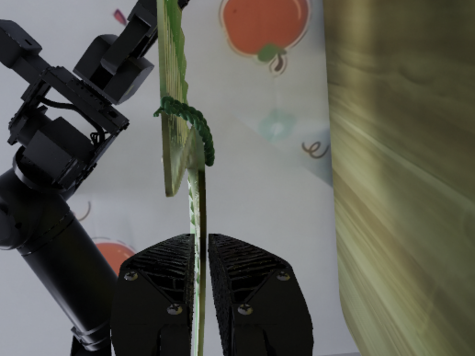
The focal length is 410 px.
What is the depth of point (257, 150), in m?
0.556
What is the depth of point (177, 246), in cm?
17.4
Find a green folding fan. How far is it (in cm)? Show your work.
Position in the image: (179, 138)
Edges: (161, 129), (206, 122)
Size in pixels = sqrt((206 - 161)**2 + (129 - 122)**2) = 46 px
Actual size ~ 2.1 cm
Depth = focal length * actual size / size in pixels = 410 * 2.1 / 46 = 18.7 cm
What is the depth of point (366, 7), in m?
0.369
